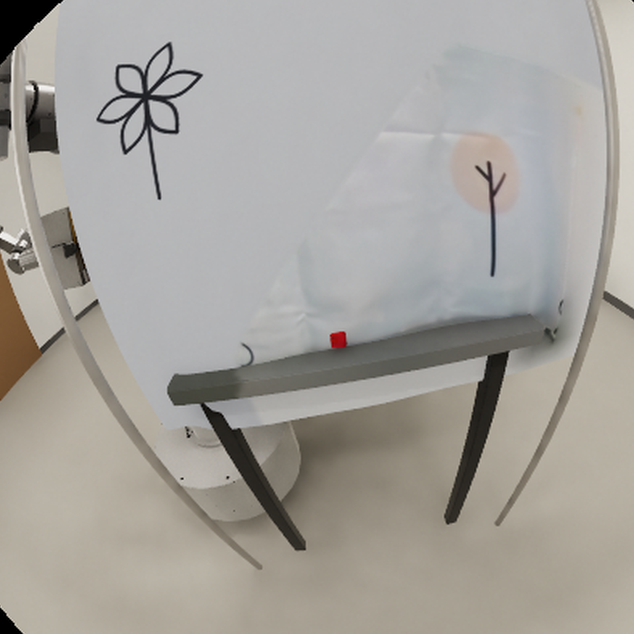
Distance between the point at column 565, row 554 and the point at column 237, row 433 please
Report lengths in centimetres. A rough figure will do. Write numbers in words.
One hundred four centimetres.
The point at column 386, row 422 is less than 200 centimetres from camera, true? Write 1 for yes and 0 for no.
1
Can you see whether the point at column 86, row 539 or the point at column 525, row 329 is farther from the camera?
The point at column 86, row 539.
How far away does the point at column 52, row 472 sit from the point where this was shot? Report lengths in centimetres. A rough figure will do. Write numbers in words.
One hundred twelve centimetres.
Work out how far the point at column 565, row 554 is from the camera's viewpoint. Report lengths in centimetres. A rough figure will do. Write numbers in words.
Forty-nine centimetres.
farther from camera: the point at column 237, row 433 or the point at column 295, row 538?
The point at column 295, row 538.
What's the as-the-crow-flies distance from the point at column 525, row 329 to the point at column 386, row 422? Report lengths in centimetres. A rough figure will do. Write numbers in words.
Ninety-four centimetres.
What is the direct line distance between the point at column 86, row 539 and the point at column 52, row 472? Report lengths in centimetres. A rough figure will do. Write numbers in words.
Sixty-four centimetres.
